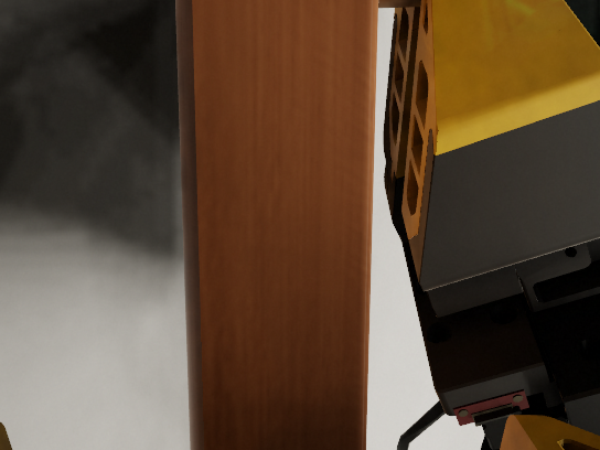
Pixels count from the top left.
Figure out whether the spot at pixel (41, 192) or the spot at pixel (538, 29) is nearer the camera.
=> The spot at pixel (538, 29)
Figure out whether the spot at pixel (1, 379) or the spot at pixel (550, 436) is nearer the camera.
=> The spot at pixel (550, 436)
Figure out whether the spot at pixel (4, 443) or the spot at pixel (157, 60) is nearer the camera.
=> The spot at pixel (4, 443)
